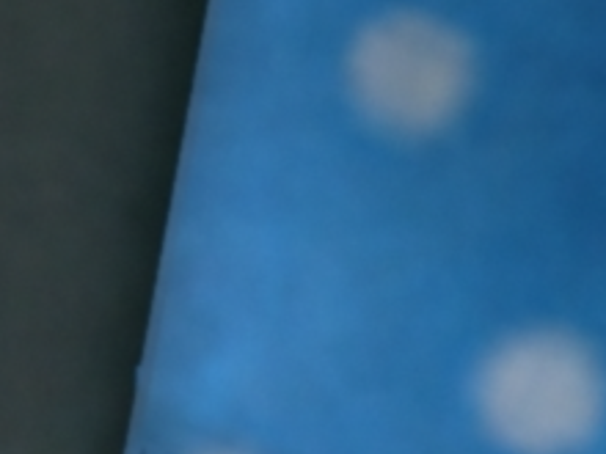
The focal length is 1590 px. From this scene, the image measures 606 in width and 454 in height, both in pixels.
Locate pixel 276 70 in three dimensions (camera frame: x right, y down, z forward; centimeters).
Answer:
(-0.2, -1.2, 11.9)

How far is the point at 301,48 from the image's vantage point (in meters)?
0.12

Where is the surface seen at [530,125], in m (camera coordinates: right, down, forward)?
(0.016, -0.007, 0.118)

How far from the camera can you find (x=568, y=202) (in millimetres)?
118

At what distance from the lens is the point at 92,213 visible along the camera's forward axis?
0.12m

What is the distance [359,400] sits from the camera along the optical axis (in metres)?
0.12

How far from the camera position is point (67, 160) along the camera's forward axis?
124mm

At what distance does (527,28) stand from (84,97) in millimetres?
34

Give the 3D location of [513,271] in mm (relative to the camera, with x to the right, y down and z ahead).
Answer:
(15, 3, 118)

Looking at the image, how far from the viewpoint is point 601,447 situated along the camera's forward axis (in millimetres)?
118

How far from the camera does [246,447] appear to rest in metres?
0.12

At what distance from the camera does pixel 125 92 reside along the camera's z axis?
12.4cm

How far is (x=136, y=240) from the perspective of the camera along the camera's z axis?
12.4cm
